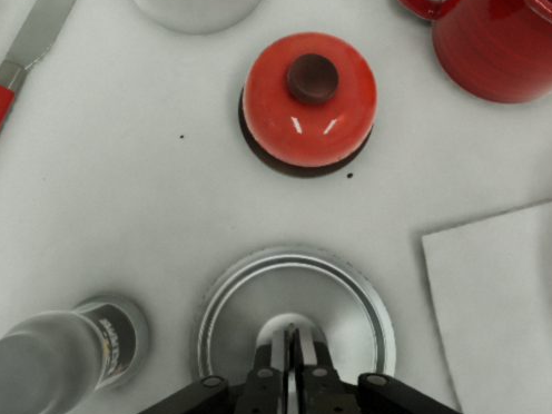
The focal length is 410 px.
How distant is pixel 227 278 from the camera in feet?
0.65

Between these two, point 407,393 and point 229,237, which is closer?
point 407,393

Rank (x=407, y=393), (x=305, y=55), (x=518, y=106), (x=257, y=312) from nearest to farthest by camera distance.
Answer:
(x=407, y=393), (x=305, y=55), (x=257, y=312), (x=518, y=106)

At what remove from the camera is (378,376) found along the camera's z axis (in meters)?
0.14

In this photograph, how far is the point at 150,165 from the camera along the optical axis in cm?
21.5

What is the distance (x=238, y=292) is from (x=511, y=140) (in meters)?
0.16

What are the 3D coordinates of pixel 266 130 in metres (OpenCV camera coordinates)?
(-0.004, -0.035, 0.184)

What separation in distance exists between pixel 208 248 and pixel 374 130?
0.11 metres

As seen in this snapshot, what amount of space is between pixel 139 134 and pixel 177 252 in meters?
0.07

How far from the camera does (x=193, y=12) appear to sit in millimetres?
203

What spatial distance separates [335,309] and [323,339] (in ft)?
0.05

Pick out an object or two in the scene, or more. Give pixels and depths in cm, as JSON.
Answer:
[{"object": "small grey shaker", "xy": [16, 378], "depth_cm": 13.3}]

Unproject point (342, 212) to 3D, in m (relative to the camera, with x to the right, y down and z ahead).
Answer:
(0.034, 0.003, 0.210)

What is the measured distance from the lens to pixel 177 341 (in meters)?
0.20

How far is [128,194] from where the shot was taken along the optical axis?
21.4cm

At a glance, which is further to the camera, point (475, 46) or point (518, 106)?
point (518, 106)

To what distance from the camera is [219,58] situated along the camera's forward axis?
223 mm

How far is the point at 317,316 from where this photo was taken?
19.3 centimetres
